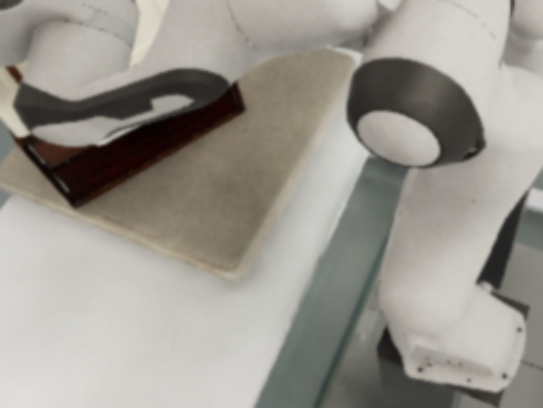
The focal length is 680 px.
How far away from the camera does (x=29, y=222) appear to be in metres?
1.354

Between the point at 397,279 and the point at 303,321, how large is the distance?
1325 millimetres

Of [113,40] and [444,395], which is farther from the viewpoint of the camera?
[444,395]

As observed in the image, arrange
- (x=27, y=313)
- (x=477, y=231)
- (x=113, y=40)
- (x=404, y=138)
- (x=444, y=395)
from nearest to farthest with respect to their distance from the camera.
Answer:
(x=404, y=138) < (x=477, y=231) < (x=113, y=40) < (x=444, y=395) < (x=27, y=313)

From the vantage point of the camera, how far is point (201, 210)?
1236mm

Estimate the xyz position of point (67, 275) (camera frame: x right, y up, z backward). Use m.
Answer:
(-0.347, -0.121, -1.284)

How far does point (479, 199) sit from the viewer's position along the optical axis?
0.617m

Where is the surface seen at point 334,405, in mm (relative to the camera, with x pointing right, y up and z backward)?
(175, -538, -1864)

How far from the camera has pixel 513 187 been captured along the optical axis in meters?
0.597

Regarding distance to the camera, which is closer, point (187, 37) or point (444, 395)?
point (187, 37)

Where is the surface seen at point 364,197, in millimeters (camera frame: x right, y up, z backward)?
(308, 22, -2215)

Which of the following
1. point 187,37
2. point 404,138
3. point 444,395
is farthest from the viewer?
point 444,395

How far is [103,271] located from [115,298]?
58 millimetres

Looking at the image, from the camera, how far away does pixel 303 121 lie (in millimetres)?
1293

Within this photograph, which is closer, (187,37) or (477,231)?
(187,37)

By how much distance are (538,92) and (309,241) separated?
715 millimetres

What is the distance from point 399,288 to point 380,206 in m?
1.456

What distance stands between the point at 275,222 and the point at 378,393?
32.84 inches

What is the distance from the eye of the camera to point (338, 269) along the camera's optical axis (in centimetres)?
211.0

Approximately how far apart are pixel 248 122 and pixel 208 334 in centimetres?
39.7

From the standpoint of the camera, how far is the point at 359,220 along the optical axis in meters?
2.179

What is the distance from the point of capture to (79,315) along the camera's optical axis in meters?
1.242

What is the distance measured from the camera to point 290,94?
1.330m
